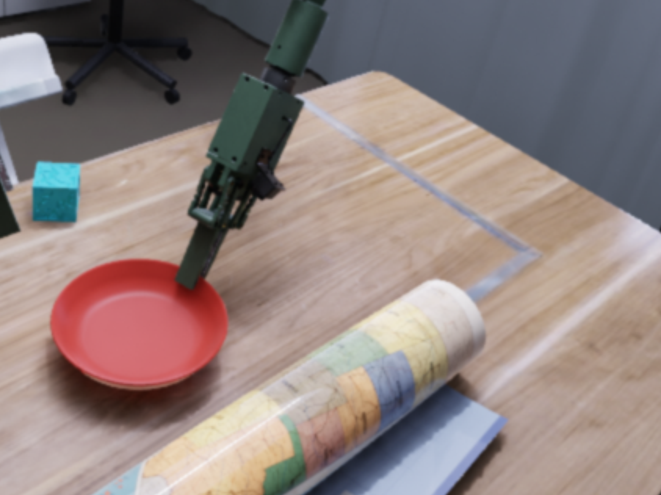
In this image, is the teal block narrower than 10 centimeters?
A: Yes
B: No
A
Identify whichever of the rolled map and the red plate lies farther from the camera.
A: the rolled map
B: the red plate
B
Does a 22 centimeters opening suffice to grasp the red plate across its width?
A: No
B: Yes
B
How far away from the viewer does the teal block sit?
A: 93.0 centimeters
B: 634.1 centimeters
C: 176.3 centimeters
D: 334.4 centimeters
A
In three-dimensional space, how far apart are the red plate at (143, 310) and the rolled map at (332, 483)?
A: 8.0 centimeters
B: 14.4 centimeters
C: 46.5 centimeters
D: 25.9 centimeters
D
